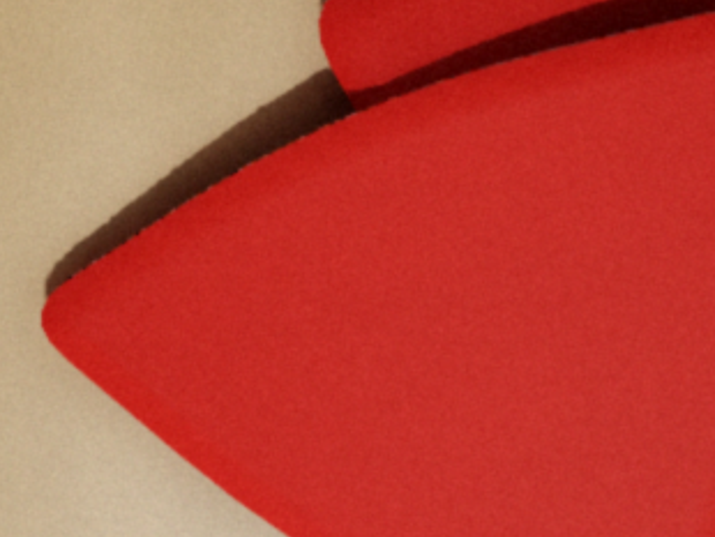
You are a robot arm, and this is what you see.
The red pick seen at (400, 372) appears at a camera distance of 0.088 m.
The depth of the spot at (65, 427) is 0.094 m.
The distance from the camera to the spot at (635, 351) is 0.086 m.
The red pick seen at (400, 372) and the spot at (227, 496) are 0.013 m apart.
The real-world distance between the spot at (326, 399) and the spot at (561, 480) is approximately 0.013 m.
